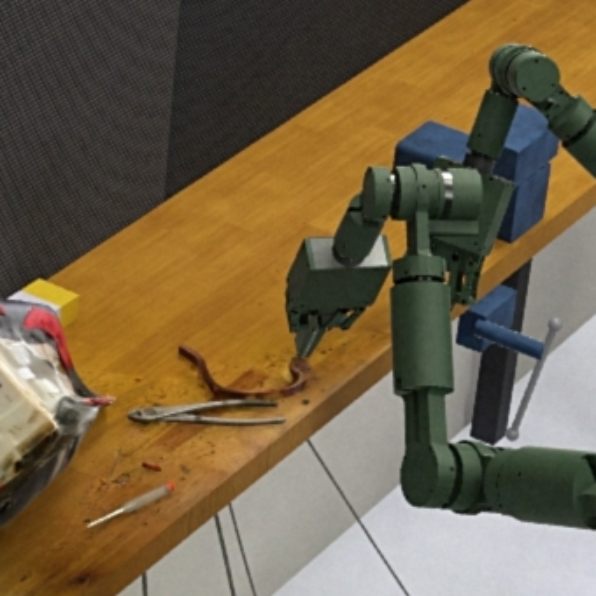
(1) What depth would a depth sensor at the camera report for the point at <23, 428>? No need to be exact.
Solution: 3.6 metres
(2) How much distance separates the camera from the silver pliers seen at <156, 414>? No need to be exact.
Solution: 3.9 metres
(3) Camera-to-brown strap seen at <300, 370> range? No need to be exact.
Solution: 4.0 metres
